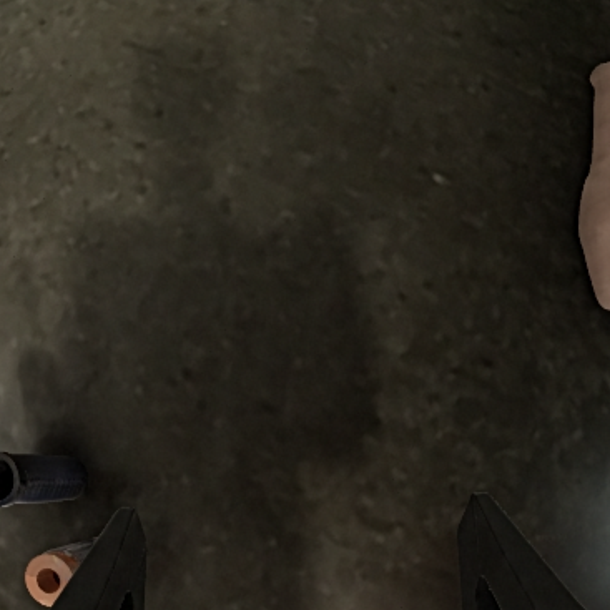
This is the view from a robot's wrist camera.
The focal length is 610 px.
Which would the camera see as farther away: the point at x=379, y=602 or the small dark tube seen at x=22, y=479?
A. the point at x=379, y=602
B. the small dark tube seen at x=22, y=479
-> A. the point at x=379, y=602
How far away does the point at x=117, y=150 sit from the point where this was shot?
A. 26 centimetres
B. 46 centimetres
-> A. 26 centimetres
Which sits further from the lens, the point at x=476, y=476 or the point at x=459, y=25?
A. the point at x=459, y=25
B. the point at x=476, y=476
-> A. the point at x=459, y=25
